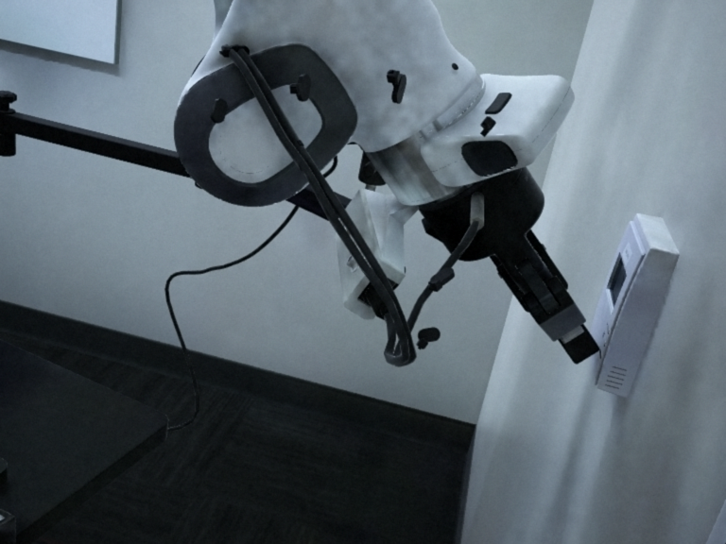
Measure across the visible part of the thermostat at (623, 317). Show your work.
Actual span ≈ 13.5 cm
Edge pixels: (598, 389), (660, 217)
Apparent span = √((660 − 598)² + (389 − 217)²) = 183 px
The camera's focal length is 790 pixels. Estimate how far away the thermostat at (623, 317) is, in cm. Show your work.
Distance from the camera = focal length × actual span / apparent span = 790 × 13.5 / 183 = 58.3 cm
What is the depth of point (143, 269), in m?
2.190
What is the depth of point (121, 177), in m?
2.100
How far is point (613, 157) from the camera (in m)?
0.910
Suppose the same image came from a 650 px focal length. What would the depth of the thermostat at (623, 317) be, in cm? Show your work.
Distance from the camera = focal length × actual span / apparent span = 650 × 13.5 / 183 = 48.0 cm
